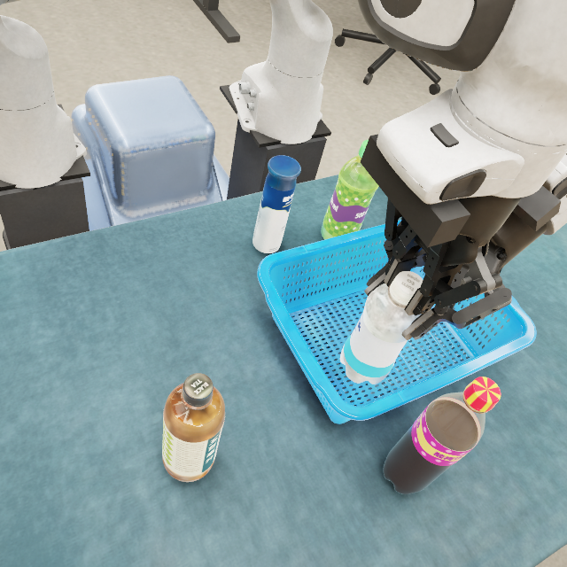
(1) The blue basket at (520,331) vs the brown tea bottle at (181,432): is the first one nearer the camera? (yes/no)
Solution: No.
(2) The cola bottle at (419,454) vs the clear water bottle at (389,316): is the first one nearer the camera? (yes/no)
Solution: No.
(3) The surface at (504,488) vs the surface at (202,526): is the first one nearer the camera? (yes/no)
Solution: No.
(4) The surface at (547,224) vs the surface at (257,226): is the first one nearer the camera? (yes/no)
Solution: Yes.
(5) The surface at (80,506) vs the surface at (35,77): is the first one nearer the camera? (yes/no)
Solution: Yes.
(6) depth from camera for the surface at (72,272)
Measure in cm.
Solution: About 83.2 cm.
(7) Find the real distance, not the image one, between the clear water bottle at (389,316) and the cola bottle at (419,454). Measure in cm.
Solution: About 19.1 cm.
